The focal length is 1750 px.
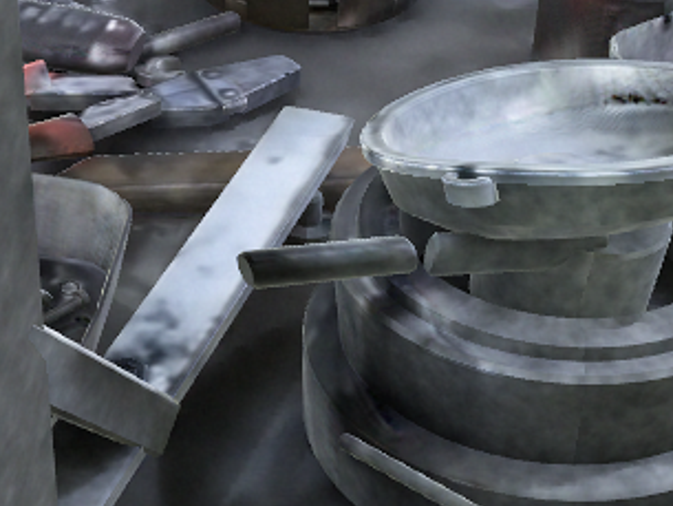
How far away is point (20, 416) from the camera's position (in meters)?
0.470

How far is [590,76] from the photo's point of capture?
655 mm

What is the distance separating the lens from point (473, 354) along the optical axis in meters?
0.557

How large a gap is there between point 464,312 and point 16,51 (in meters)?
0.198

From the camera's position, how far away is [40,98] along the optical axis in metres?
0.820

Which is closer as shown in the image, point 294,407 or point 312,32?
point 294,407

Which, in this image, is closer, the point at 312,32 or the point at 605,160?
the point at 605,160

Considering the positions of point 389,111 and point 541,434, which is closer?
point 541,434

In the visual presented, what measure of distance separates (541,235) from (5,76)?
19.8 centimetres

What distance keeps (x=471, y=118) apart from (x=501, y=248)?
93 millimetres

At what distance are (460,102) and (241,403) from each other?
0.140 metres

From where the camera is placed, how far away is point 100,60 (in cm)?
84.3

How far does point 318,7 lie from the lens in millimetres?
907

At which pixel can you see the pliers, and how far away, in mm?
[276,76], 844 mm

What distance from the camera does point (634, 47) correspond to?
0.787 metres

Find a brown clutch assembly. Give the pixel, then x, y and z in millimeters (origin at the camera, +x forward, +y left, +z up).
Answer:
[285,12], at (902, 26, 124)

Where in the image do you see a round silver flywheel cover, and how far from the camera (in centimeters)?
(429, 135), 63.7 centimeters

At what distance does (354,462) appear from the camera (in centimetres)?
60.2

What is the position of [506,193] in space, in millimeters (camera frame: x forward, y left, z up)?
(536, -52, 18)

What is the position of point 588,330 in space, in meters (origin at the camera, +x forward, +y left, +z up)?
(0.559, -0.081, -0.025)
